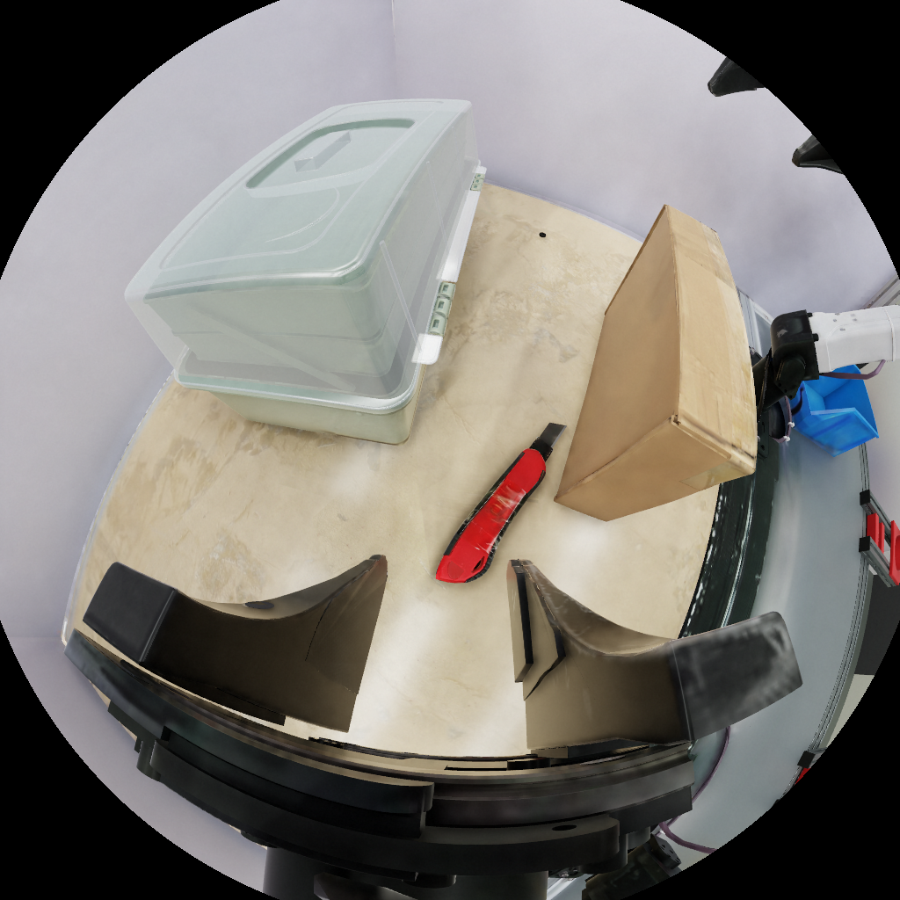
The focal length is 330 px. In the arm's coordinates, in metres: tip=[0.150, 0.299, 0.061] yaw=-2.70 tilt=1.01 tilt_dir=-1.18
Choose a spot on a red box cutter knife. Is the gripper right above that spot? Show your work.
Red box cutter knife: at (482, 521)
Going straight down, the gripper lands at: (445, 556)
Error right in the picture ≈ 0.032 m
Error up in the picture ≈ 0.032 m
Picture right, in the arm's axes = (cos(yaw), sin(yaw)) = (cos(-2.70), sin(-2.70)) = (-0.904, -0.427)
Picture up, in the arm's axes = (-sin(yaw), cos(yaw)) = (0.427, -0.904)
Move = error right · picture right + error up · picture up = 0.032 · (-0.904, -0.427) + 0.032 · (0.427, -0.904) = (-0.015, -0.043) m
New position = tip + move = (0.150, 0.299) + (-0.015, -0.043) = (0.135, 0.256) m
Distance to move = √((-0.015)² + (-0.043)²) = 0.046 m
Lined up (within 0.02 m)? 0.046 ≥ 0.02, so no
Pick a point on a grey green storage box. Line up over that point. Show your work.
Grey green storage box: at (308, 320)
Going straight down, the gripper lands at: (445, 556)
Error right in the picture ≈ -0.073 m
Error up in the picture ≈ 0.103 m
Picture right, in the arm's axes = (cos(yaw), sin(yaw)) = (cos(-2.70), sin(-2.70)) = (-0.904, -0.427)
Picture up, in the arm's axes = (-sin(yaw), cos(yaw)) = (0.427, -0.904)
Move = error right · picture right + error up · picture up = -0.073 · (-0.904, -0.427) + 0.103 · (0.427, -0.904) = (0.110, -0.062) m
New position = tip + move = (0.150, 0.299) + (0.110, -0.062) = (0.260, 0.237) m
Distance to move = √(0.110² + (-0.062)²) = 0.126 m
Lined up to begin with (within 0.02 m)? 0.126 ≥ 0.02, so no
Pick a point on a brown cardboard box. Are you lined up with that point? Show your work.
Brown cardboard box: at (667, 433)
Going straight down, the gripper lands at: (445, 556)
Error right in the picture ≈ 0.105 m
Error up in the picture ≈ 0.053 m
Picture right, in the arm's axes = (cos(yaw), sin(yaw)) = (cos(-2.70), sin(-2.70)) = (-0.904, -0.427)
Picture up, in the arm's axes = (-sin(yaw), cos(yaw)) = (0.427, -0.904)
Move = error right · picture right + error up · picture up = 0.105 · (-0.904, -0.427) + 0.053 · (0.427, -0.904) = (-0.072, -0.093) m
New position = tip + move = (0.150, 0.299) + (-0.072, -0.093) = (0.078, 0.206) m
Distance to move = √((-0.072)² + (-0.093)²) = 0.118 m
Lined up (within 0.02 m)? 0.118 ≥ 0.02, so no
